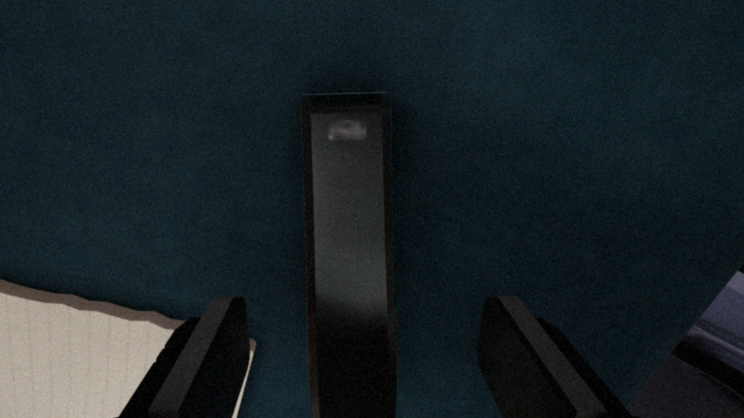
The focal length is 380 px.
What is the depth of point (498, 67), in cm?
13.7
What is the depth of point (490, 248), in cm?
16.5
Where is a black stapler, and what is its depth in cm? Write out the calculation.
Pixel: (345, 304)
Endpoints: (306, 273), (394, 271)
Apparent size = sqrt((394 - 306)^2 + (273 - 271)^2) = 88 px
Actual size: about 2.6 cm
Distance = focal length * actual size / apparent size = 380 * 2.6 / 88 = 11.2 cm
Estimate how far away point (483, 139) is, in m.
0.147
